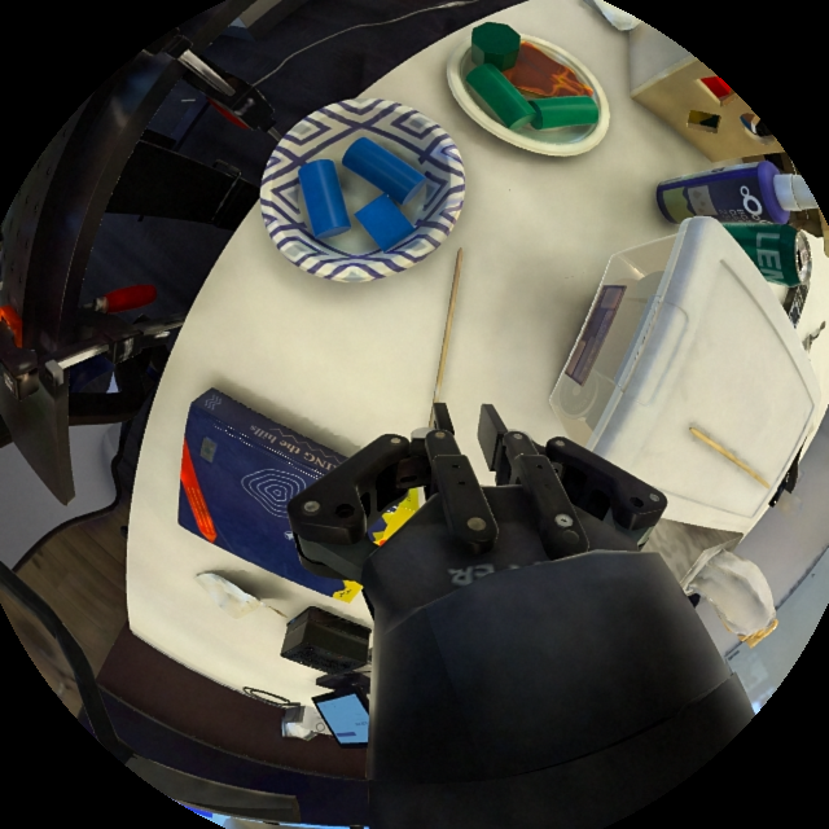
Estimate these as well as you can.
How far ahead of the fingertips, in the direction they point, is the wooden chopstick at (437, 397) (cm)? 9.9 cm
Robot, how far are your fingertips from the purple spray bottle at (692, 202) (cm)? 28.9 cm
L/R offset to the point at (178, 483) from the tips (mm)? left by 336 mm
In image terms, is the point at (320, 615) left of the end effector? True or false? true
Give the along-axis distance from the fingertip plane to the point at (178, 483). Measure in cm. 10.4 cm
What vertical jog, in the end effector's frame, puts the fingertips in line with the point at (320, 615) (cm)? down by 39.2 cm
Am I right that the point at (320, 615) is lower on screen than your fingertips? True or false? true
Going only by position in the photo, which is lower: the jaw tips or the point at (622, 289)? the jaw tips
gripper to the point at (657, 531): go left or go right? right
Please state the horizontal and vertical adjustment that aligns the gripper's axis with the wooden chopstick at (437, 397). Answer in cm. left by 0.5 cm, down by 2.6 cm
